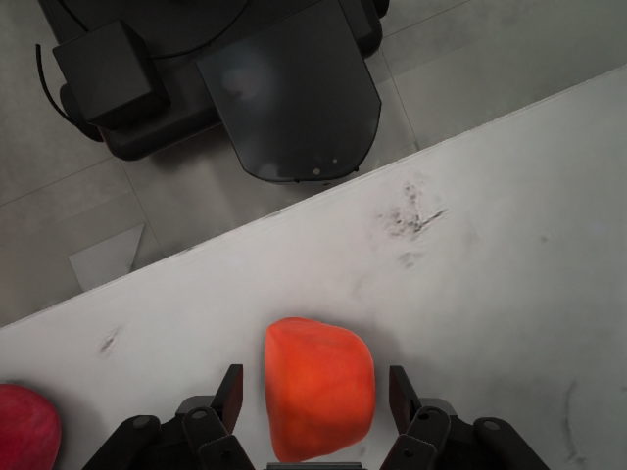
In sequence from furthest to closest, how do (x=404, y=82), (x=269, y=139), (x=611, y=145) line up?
(x=404, y=82), (x=269, y=139), (x=611, y=145)

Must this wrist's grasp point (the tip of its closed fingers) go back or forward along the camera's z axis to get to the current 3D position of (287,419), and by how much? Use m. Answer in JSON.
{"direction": "back", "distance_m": 0.038}

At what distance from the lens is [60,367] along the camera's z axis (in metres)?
0.19

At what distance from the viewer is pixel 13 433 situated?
165 millimetres

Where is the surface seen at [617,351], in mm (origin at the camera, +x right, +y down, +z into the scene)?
(176, 67, 193)

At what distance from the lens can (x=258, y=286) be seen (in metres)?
0.19

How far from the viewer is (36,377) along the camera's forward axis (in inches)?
7.68

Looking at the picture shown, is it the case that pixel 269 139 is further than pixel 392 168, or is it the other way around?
pixel 269 139

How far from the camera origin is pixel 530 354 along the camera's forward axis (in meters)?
0.19

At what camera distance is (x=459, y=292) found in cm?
19.0

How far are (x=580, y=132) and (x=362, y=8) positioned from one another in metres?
0.51

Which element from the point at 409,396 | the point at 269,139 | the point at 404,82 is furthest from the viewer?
the point at 404,82

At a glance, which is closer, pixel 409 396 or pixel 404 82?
pixel 409 396

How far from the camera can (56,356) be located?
19.4 cm

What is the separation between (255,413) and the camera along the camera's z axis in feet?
0.65

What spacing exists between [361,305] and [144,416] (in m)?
0.12

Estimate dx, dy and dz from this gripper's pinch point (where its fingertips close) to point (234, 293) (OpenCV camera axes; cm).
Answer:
(-4.6, -4.2, 1.0)

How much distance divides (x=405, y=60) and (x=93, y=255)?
2.582ft

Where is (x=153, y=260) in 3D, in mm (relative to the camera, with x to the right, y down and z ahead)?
(-353, 57, 735)

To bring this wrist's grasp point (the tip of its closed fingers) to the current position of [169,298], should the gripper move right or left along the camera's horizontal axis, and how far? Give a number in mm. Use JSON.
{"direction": "left", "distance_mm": 83}

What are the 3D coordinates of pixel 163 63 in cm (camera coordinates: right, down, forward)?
(-25.9, -29.6, 57.3)

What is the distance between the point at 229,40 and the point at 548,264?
0.59 metres

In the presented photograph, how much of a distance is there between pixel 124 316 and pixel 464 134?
0.708 feet

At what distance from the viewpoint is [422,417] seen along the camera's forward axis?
129mm

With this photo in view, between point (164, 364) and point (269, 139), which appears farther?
point (269, 139)

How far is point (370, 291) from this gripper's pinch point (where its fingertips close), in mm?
54

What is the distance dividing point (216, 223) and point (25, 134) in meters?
0.44
